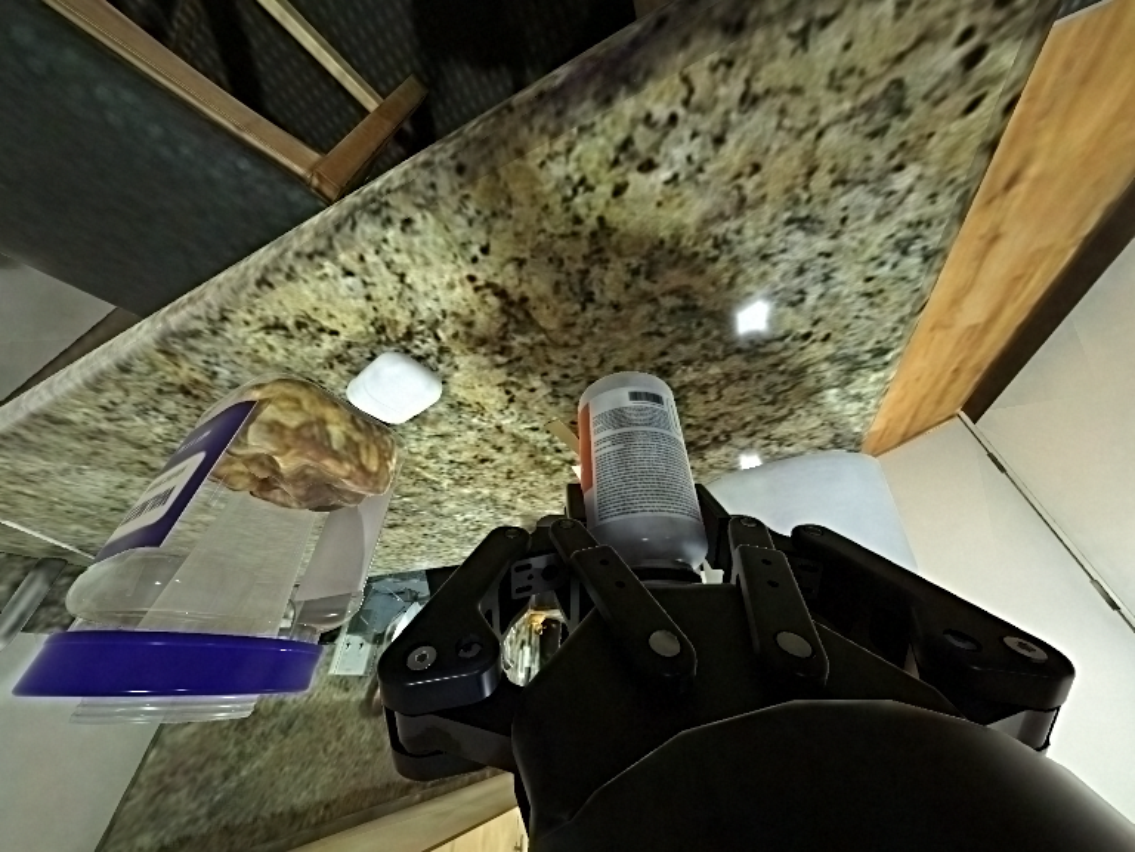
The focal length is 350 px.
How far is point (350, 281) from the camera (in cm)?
18.5
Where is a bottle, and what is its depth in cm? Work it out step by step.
Location: (639, 434)
Edge pixels: (582, 489), (689, 464)
Apparent size = √((689 - 582)² + (489 - 464)²) = 110 px
True size ≈ 4.7 cm
Distance from the camera = focal length × true size / apparent size = 350 × 4.7 / 110 = 15.0 cm
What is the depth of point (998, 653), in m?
0.071
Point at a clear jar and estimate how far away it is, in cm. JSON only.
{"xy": [216, 539], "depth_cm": 17.5}
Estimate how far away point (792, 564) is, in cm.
11.5
